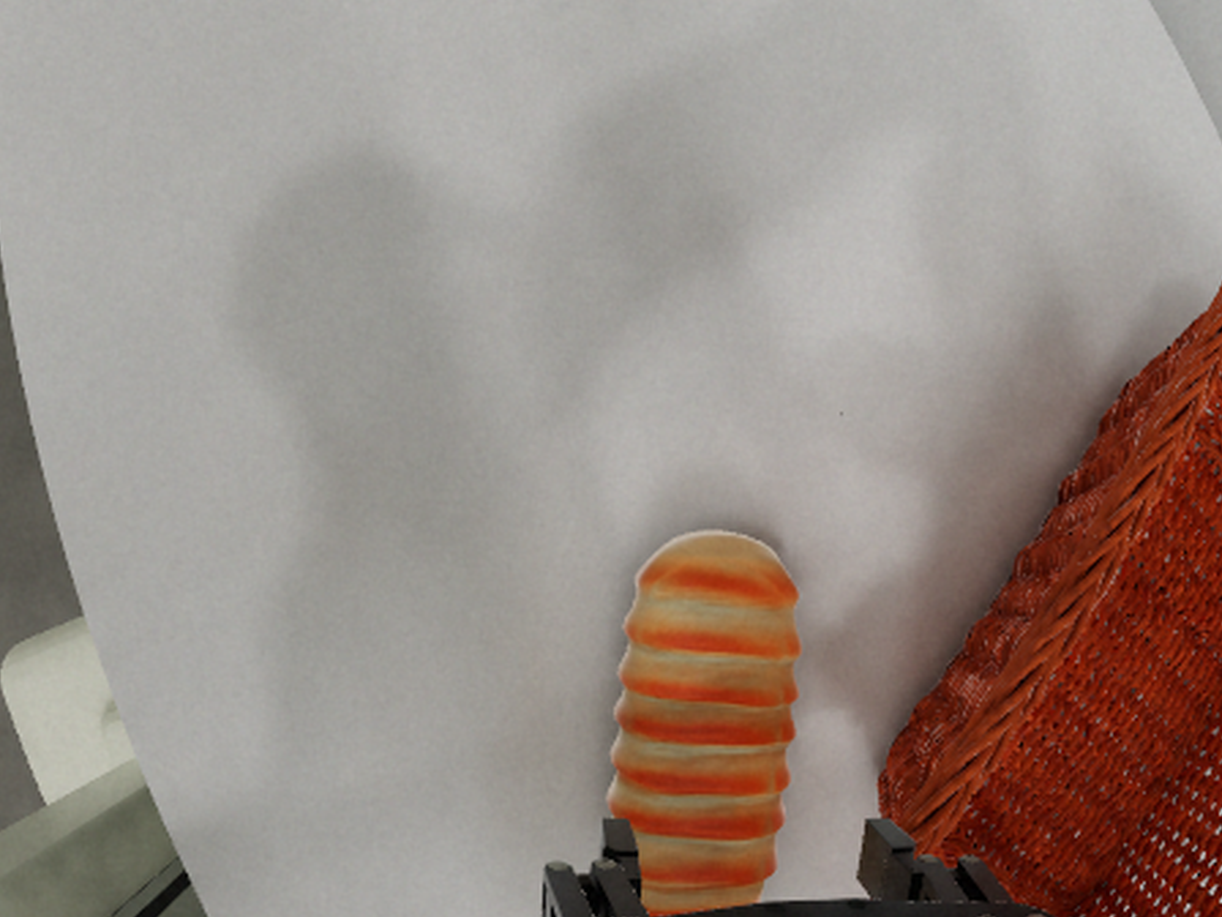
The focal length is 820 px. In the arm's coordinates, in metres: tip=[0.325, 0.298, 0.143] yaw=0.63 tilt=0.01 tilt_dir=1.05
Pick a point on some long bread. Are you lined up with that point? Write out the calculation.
Long bread: at (724, 678)
Going straight down, the gripper lands at: (699, 768)
Offset right in the image ≈ 0.005 m
Offset up in the image ≈ 0.031 m
Image right, in the arm's axes = (cos(yaw), sin(yaw)) = (cos(0.63), sin(0.63)) = (0.808, 0.589)
Image up, in the arm's axes = (-sin(yaw), cos(yaw)) = (-0.589, 0.808)
Move = offset right · image right + offset up · image up = 0.005 · (0.808, 0.589) + 0.031 · (-0.589, 0.808) = (-0.014, 0.028) m
Target = tip + move = (0.325, 0.298) + (-0.014, 0.028) = (0.311, 0.326) m
Length of the move = √((-0.014)² + 0.028²) = 0.031 m
Lined up (within 0.02 m)? 0.031 ≥ 0.02, so no
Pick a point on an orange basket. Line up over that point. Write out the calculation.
Orange basket: at (988, 680)
Going straight down, the gripper lands at: (699, 768)
Offset right in the image ≈ 0.093 m
Offset up in the image ≈ 0.035 m
Image right, in the arm's axes = (cos(yaw), sin(yaw)) = (cos(0.63), sin(0.63)) = (0.808, 0.589)
Image up, in the arm's axes = (-sin(yaw), cos(yaw)) = (-0.589, 0.808)
Move = offset right · image right + offset up · image up = 0.093 · (0.808, 0.589) + 0.035 · (-0.589, 0.808) = (0.055, 0.083) m
Target = tip + move = (0.325, 0.298) + (0.055, 0.083) = (0.380, 0.381) m
Length of the move = √(0.055² + 0.083²) = 0.100 m
Lined up before the move (within 0.02 m)? 0.100 ≥ 0.02, so no
